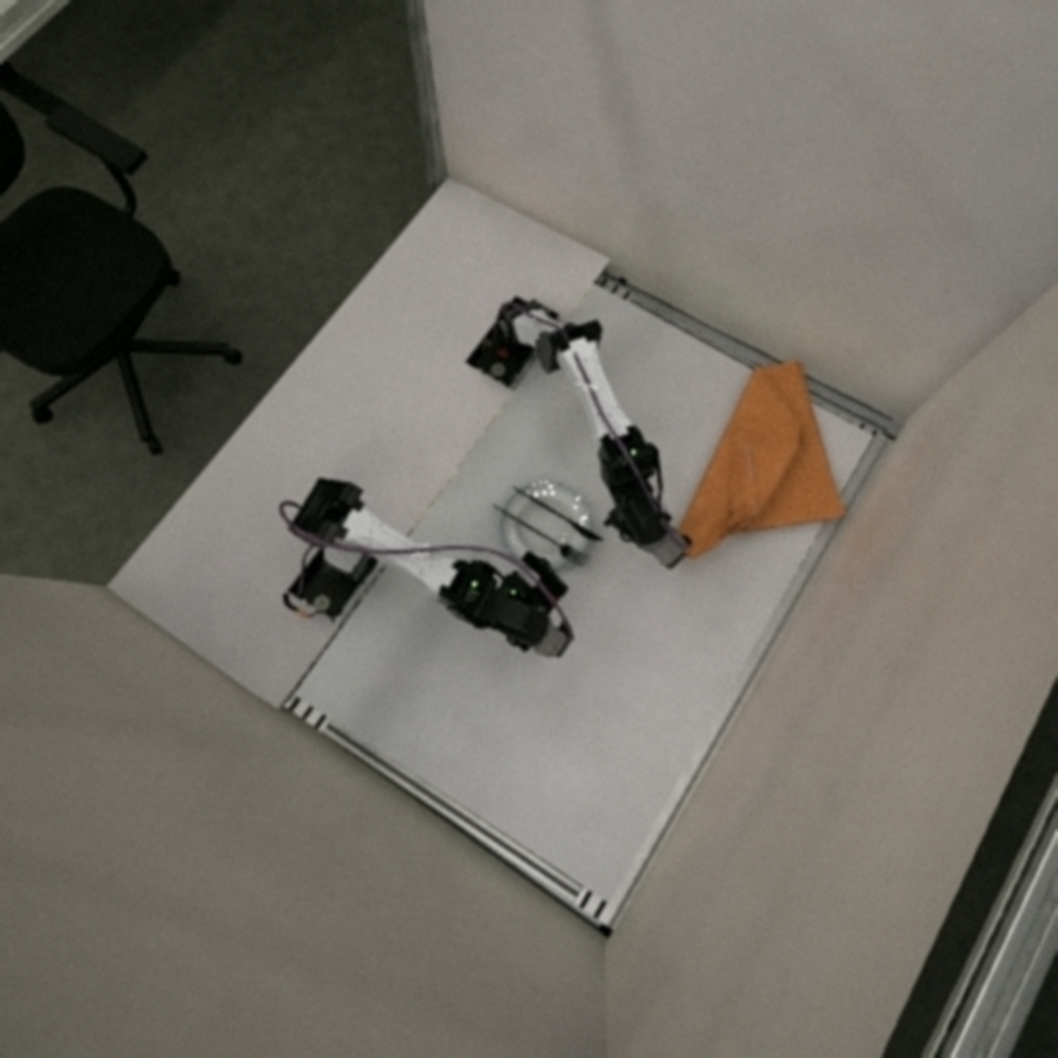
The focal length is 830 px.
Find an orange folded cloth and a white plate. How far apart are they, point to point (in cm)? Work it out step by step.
Orange folded cloth: at (771, 445), depth: about 170.6 cm
White plate: at (577, 509), depth: about 165.6 cm
Difference in the image plane: about 42.5 cm
Depth difference = 170.6 - 165.6 = 5.0 cm
Straight-line distance = sqrt(difference in the image plane^2 + depth difference^2) = sqrt(42.5^2 + 5.0^2) = 42.8 cm
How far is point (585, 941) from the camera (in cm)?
141.2
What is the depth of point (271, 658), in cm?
157.9
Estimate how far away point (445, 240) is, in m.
1.88
